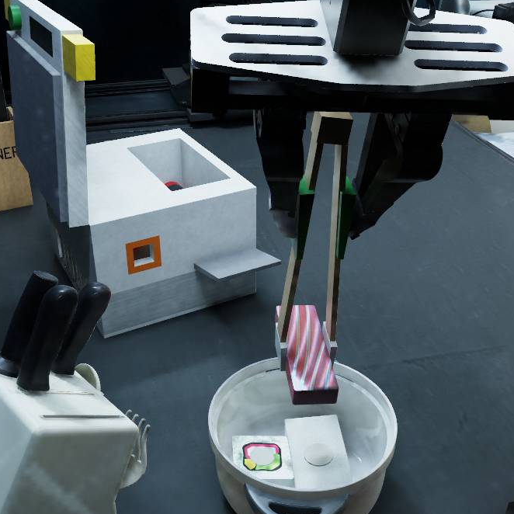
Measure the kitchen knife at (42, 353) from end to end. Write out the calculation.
Physical size ≈ 5.4 cm
Edge pixels: (30, 390), (65, 285)
Apparent size = √((65 - 30)² + (390 - 285)²) = 111 px
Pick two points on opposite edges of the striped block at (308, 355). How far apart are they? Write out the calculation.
Physical size ≈ 2.7 cm
Edge pixels: (286, 360), (328, 351)
Apparent size = √((328 - 286)² + (360 - 351)²) = 43 px
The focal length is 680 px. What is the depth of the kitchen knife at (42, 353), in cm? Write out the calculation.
Distance from the camera = focal length · physical size / apparent size = 680 · 5.4 / 111 = 33.1 cm
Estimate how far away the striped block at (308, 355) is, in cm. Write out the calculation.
Distance from the camera = focal length · physical size / apparent size = 680 · 2.7 / 43 = 42.7 cm
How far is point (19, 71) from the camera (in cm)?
57.8
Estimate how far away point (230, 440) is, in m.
0.47
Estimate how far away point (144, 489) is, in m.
0.45
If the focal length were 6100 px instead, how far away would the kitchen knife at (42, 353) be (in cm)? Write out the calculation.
Distance from the camera = focal length · physical size / apparent size = 6100 · 5.4 / 111 = 296.8 cm
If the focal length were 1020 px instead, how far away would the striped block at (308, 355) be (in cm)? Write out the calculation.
Distance from the camera = focal length · physical size / apparent size = 1020 · 2.7 / 43 = 64.0 cm
